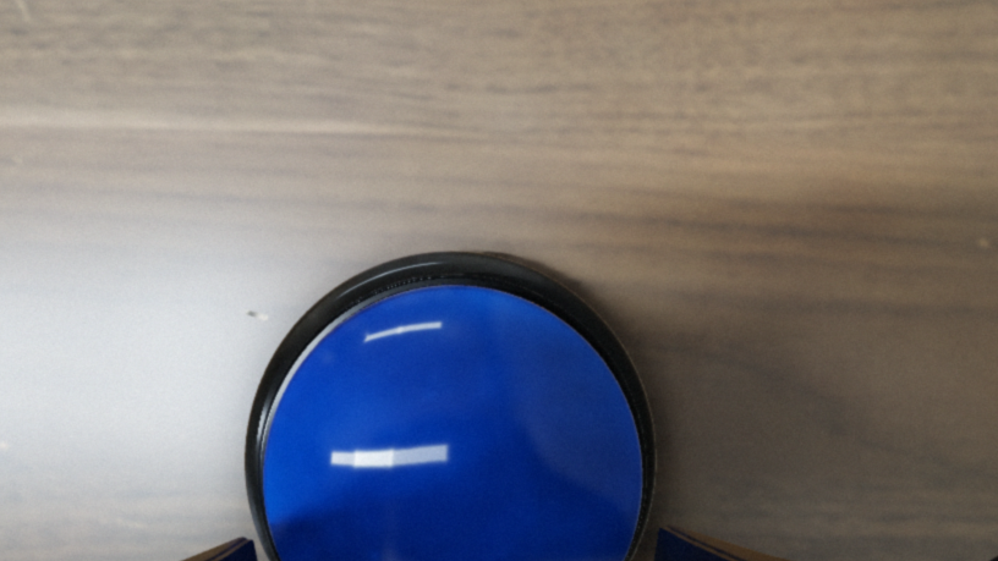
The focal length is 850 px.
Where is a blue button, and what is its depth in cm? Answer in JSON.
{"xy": [445, 421], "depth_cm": 15.5}
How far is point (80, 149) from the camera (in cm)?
19.8
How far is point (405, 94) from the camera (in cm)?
20.1
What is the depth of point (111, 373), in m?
0.194
